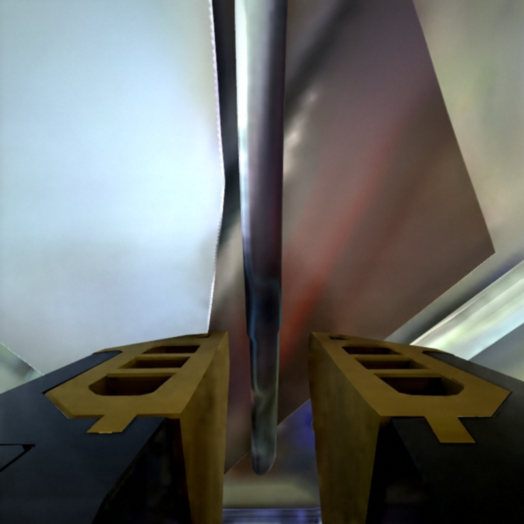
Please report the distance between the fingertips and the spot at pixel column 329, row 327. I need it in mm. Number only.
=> 21
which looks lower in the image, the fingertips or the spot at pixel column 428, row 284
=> the fingertips
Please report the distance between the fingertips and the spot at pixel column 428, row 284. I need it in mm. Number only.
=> 52
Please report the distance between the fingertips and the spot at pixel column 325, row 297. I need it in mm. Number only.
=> 25
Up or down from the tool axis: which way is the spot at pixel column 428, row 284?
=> up
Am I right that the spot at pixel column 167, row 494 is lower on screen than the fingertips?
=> yes
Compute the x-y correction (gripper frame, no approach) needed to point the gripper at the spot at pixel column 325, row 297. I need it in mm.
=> right by 17; up by 17
